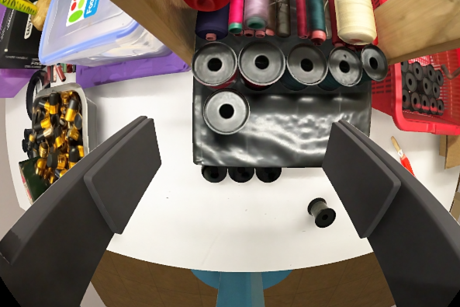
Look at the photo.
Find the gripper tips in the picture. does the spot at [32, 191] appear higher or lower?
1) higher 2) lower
2
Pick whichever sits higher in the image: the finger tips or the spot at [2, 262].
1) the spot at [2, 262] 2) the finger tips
2
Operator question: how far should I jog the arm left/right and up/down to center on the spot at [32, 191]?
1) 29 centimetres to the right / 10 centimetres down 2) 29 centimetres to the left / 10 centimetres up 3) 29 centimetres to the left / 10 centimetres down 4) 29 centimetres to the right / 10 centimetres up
3
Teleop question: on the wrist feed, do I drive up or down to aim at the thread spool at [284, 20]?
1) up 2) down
1
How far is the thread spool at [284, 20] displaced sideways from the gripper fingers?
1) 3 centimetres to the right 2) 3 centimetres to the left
1
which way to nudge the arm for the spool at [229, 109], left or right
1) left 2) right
1
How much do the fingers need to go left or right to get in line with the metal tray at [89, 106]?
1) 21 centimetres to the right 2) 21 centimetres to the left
2
